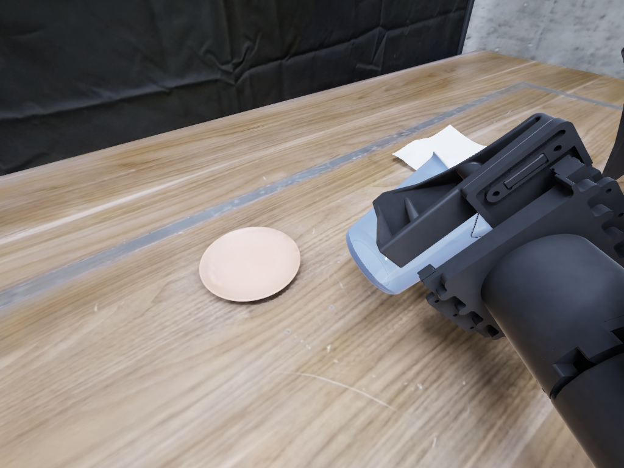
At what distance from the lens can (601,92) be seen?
0.700 metres

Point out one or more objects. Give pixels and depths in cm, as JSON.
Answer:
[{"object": "pink dish", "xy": [241, 279], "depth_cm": 30.9}]

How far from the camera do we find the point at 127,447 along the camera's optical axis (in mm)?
209

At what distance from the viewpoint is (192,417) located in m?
0.222

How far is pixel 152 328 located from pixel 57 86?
15.44 inches

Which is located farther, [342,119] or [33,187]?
[342,119]

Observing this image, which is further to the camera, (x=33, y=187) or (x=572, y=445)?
(x=33, y=187)

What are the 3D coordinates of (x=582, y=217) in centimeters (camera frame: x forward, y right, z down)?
(14.3, 12.2, -0.7)

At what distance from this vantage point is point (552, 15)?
0.830 m

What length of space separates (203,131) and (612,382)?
59.6 centimetres

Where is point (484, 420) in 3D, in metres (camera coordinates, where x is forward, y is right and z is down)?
(0.220, 0.120, 0.130)

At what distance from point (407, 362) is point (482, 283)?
116 mm

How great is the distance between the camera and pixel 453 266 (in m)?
0.162

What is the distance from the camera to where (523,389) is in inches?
9.24

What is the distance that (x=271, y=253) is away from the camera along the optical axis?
1.096 ft

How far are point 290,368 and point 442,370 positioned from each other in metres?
0.118

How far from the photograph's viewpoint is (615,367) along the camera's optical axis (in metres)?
0.105

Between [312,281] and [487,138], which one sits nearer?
[312,281]
